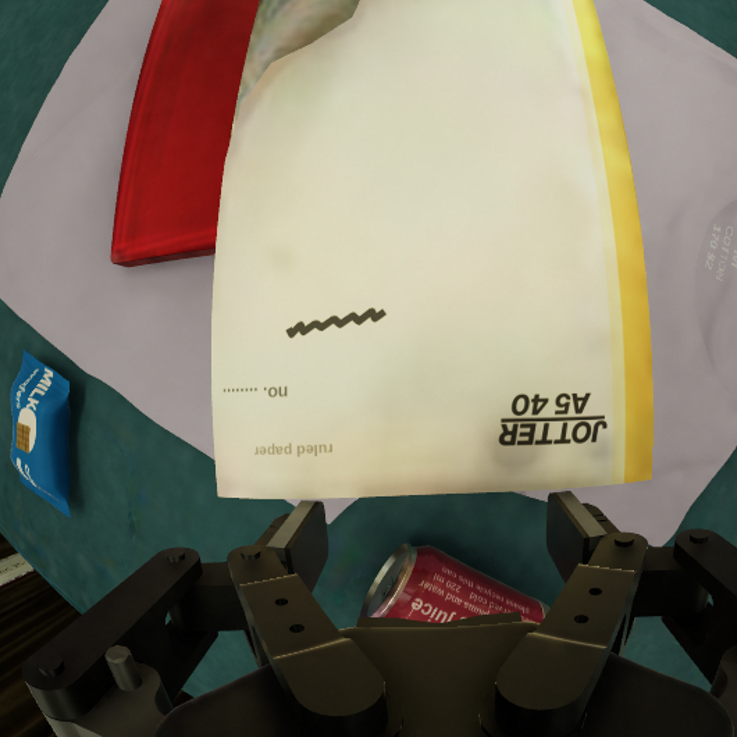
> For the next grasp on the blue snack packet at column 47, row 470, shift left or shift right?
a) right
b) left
b)
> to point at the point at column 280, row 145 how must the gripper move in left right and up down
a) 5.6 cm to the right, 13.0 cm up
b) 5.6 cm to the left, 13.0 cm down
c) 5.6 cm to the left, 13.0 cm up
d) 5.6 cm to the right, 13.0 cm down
c)
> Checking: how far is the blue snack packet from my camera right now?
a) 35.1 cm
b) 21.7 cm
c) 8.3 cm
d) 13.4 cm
b)
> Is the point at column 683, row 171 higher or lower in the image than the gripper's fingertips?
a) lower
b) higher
b)
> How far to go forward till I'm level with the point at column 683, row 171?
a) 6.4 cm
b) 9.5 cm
b)
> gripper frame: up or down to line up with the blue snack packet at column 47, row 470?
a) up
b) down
b)
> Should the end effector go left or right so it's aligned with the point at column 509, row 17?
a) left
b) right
b)
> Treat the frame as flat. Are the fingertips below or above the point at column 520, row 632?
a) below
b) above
b)
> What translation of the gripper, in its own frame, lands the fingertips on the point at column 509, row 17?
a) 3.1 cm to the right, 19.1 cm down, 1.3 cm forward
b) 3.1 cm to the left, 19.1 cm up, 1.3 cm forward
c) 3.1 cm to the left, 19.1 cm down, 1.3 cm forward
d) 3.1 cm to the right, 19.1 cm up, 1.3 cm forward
d)
